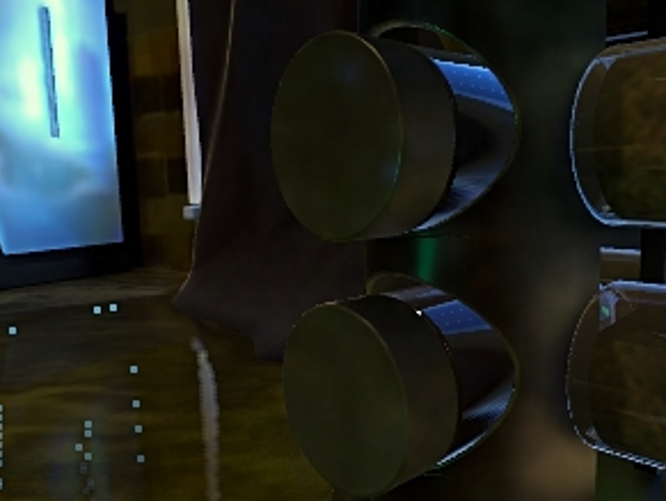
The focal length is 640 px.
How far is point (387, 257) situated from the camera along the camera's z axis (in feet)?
0.489

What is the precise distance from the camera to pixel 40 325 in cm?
54.7

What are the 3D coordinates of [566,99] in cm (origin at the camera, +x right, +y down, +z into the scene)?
(5.3, -3.4, 13.9)

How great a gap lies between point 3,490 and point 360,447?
0.185m

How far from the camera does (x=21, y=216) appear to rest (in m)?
0.733

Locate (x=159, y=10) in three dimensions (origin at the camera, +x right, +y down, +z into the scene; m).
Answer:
(-0.202, -0.288, 0.806)

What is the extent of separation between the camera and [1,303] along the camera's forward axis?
0.658 m

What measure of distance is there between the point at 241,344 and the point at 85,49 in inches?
19.20

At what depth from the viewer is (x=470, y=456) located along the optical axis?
0.475ft

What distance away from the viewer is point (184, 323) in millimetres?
531

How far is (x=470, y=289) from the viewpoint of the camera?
14.0 cm

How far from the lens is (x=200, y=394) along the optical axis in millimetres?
355

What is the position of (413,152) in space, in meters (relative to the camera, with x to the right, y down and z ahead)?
(0.016, -0.018, 0.119)

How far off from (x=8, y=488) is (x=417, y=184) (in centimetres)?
22.0

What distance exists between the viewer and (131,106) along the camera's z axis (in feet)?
2.804
